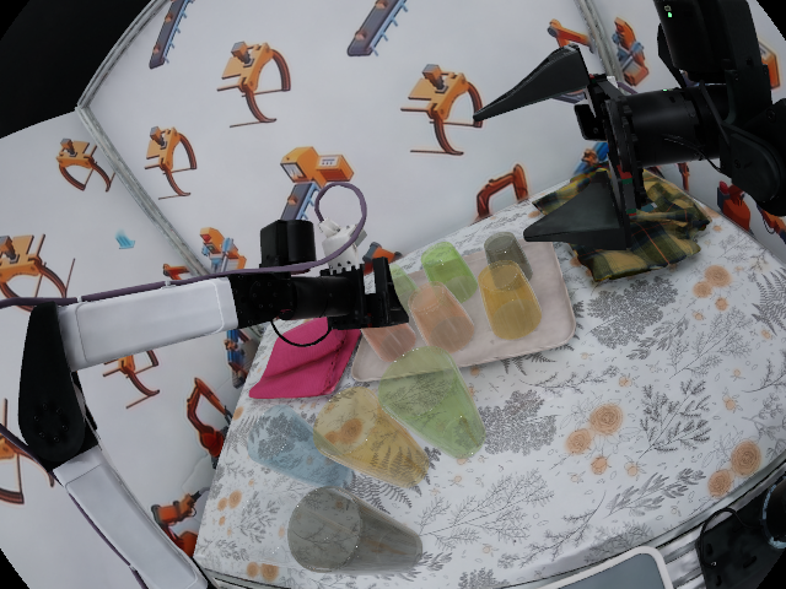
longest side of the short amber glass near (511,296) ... 11.4 cm
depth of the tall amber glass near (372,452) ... 28.4 cm
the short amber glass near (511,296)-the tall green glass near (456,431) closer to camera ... the tall green glass
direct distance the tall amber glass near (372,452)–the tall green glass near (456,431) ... 8.5 cm
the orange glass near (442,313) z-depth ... 45.2 cm
